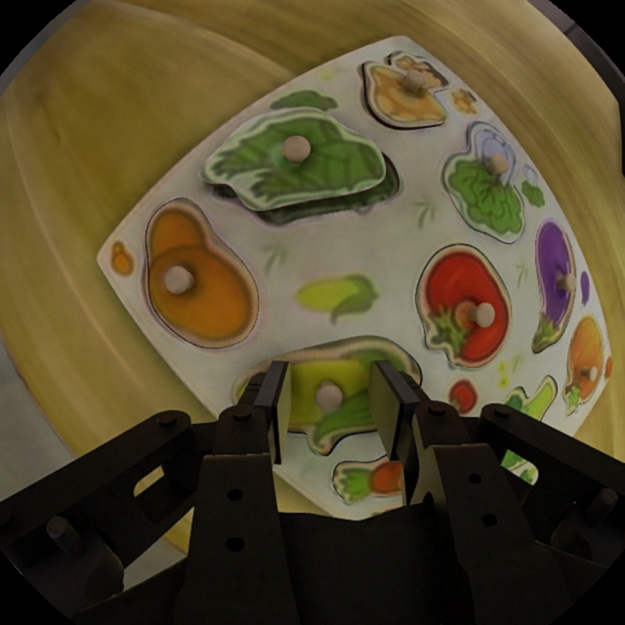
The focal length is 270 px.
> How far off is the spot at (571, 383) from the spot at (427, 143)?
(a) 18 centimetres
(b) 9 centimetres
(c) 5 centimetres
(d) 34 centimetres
a
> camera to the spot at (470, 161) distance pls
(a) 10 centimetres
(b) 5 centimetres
a
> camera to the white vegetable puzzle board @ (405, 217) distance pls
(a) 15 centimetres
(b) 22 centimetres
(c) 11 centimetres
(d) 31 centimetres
c
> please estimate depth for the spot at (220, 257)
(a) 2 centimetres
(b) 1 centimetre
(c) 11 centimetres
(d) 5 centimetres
c
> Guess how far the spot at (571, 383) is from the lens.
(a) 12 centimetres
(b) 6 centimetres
a
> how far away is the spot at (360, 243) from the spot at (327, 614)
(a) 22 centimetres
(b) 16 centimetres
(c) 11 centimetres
c
